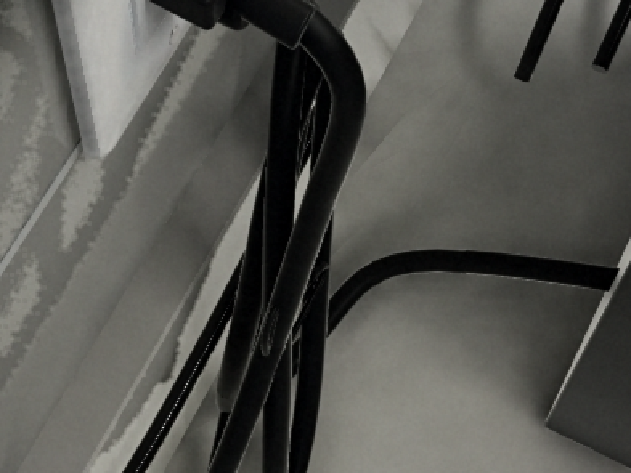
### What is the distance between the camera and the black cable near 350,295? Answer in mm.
543 millimetres

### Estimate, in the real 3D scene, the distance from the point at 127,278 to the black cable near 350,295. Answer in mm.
117 millimetres

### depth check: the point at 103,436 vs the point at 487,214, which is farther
the point at 487,214

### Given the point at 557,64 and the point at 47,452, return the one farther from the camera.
the point at 557,64

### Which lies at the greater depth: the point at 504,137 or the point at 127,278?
the point at 504,137

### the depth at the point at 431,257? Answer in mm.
537 millimetres

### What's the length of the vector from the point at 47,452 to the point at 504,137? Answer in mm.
252 millimetres

